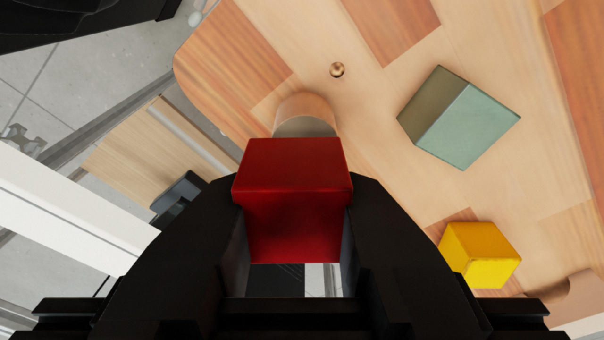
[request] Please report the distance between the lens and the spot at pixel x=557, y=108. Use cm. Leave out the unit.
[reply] 13.2
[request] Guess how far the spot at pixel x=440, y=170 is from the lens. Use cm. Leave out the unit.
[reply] 15.4
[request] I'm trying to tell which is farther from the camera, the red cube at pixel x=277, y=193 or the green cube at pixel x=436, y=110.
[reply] green cube
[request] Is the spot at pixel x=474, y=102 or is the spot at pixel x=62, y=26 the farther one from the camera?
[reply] spot at pixel x=62, y=26
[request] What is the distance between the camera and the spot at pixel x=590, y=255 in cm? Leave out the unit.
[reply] 19.5
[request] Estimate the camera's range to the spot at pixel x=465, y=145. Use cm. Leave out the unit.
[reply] 11.2
